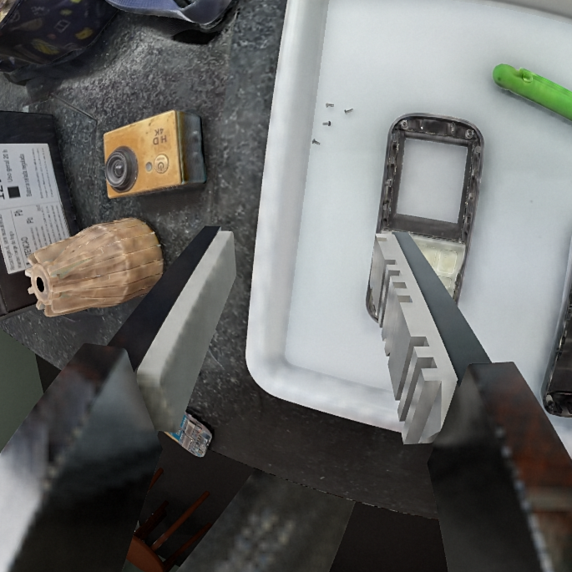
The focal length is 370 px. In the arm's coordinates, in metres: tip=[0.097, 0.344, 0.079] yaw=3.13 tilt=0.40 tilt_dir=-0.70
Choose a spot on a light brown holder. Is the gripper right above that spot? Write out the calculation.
Light brown holder: at (118, 253)
Spot straight below the gripper: (378, 217)
Error right in the picture ≈ -0.140 m
Error up in the picture ≈ -0.024 m
Picture right, in the arm's axes = (cos(yaw), sin(yaw)) = (cos(3.13), sin(3.13)) = (-1.000, 0.012)
Picture up, in the arm's axes = (-sin(yaw), cos(yaw)) = (-0.012, -1.000)
Move = error right · picture right + error up · picture up = -0.140 · (-1.000, 0.012) + (-0.024) · (-0.012, -1.000) = (0.140, 0.022) m
Target = tip + move = (0.097, 0.344) + (0.140, 0.022) = (0.237, 0.366) m
Length of the move = √(0.140² + 0.022²) = 0.142 m
Lined up (within 0.02 m)? 0.142 ≥ 0.02, so no
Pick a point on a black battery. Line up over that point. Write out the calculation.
Black battery: at (10, 190)
Spot straight below the gripper: (378, 217)
Error right in the picture ≈ -0.240 m
Error up in the picture ≈ 0.016 m
Picture right, in the arm's axes = (cos(yaw), sin(yaw)) = (cos(3.13), sin(3.13)) = (-1.000, 0.012)
Picture up, in the arm's axes = (-sin(yaw), cos(yaw)) = (-0.012, -1.000)
Move = error right · picture right + error up · picture up = -0.240 · (-1.000, 0.012) + 0.016 · (-0.012, -1.000) = (0.240, -0.019) m
Target = tip + move = (0.097, 0.344) + (0.240, -0.019) = (0.337, 0.325) m
Length of the move = √(0.240² + (-0.019)²) = 0.241 m
Lined up before moving (within 0.02 m)? 0.241 ≥ 0.02, so no
